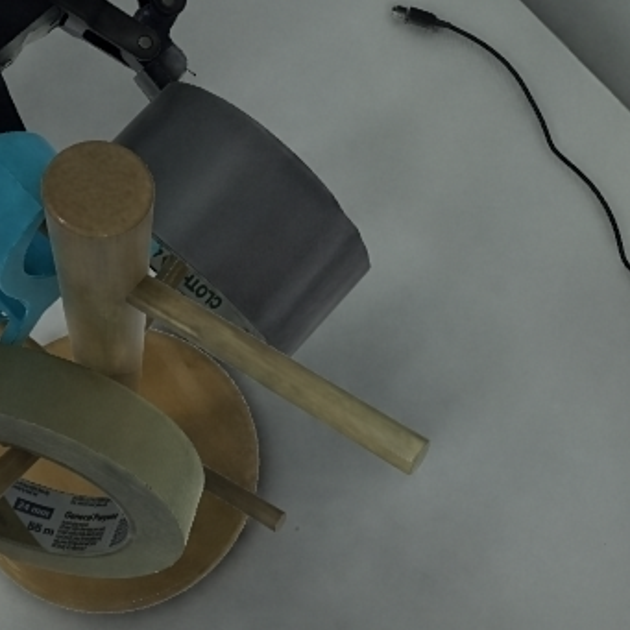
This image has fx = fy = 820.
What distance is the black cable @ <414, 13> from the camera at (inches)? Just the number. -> 25.2
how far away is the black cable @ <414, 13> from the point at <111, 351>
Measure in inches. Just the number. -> 19.3
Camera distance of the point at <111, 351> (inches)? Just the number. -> 9.5
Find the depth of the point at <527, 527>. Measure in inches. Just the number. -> 20.8
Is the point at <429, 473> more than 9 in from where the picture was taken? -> yes
